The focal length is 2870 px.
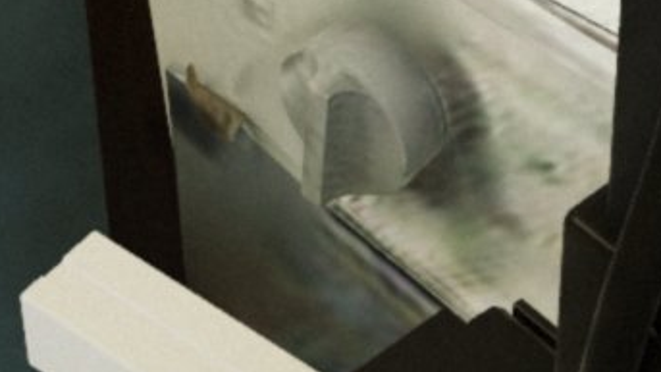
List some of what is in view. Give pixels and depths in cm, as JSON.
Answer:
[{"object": "gray stove knob", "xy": [374, 130], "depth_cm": 62.3}]

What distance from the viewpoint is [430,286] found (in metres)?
0.671

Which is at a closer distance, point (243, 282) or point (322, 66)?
point (322, 66)

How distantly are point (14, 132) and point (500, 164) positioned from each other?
14.74 inches

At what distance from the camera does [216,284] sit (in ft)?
2.445

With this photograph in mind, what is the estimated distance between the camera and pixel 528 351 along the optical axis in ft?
1.092

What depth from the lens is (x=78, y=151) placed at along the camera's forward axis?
1.006m

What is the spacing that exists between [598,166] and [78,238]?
1.521 ft

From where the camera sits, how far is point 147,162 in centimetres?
74.1

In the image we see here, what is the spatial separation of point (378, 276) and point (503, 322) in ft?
1.140

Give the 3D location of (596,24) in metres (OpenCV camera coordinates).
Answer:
(0.051, -0.031, 0.554)

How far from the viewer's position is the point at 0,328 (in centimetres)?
102.9

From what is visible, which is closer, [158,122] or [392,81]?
[392,81]

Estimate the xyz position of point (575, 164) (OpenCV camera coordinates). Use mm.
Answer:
(51, -4, 604)

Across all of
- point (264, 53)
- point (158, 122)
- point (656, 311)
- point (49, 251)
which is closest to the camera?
point (656, 311)

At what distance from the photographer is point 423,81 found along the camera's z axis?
0.622 m

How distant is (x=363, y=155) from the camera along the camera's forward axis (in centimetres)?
63.1

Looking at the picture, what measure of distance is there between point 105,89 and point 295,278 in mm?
72
